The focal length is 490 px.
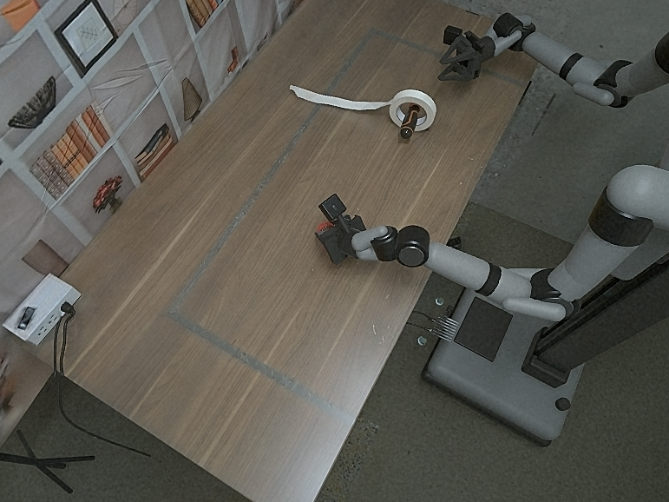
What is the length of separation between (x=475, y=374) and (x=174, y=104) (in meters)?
1.274

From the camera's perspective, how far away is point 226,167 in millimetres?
1244

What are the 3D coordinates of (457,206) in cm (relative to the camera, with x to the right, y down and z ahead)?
(30.2, -11.0, 120.1)

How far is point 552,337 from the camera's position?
1548 millimetres

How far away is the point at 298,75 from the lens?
1398 millimetres

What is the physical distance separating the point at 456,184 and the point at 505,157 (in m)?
0.834

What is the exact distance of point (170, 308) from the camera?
1062 mm

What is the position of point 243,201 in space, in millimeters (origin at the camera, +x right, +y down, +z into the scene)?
(-226, -123, 1197)

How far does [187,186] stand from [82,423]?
1119 millimetres

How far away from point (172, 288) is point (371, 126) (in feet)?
2.193

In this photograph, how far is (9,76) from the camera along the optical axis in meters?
0.761

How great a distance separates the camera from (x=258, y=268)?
1.112 m

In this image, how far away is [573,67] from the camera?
1.171 m

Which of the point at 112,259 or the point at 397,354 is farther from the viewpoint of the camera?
the point at 397,354

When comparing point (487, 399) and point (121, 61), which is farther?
point (487, 399)

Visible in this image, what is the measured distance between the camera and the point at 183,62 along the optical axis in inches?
45.45

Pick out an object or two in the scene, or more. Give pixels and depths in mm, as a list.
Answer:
- white power strip box (42, 312): 1003 mm
- white masking tape (426, 100): 1213 mm

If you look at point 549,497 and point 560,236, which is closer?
point 549,497
